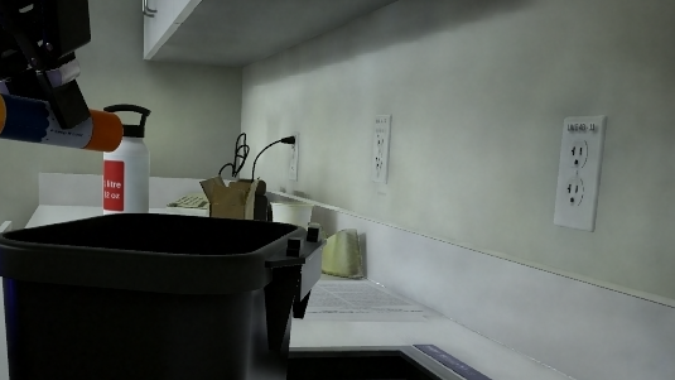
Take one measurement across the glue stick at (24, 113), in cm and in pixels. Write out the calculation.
Physical size ≈ 2.7 cm
Edges: (20, 141), (27, 97)
Size in the image = √((27 − 20)² + (141 − 97)²) = 45 px
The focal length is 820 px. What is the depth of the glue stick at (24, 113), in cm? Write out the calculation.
Depth = focal length × physical size / size in the image = 820 × 2.7 / 45 = 49.2 cm
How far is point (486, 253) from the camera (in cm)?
100.2
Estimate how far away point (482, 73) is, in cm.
106.9
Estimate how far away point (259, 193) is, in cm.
206.8
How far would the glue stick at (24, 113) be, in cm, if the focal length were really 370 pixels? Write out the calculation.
Depth = focal length × physical size / size in the image = 370 × 2.7 / 45 = 22.2 cm
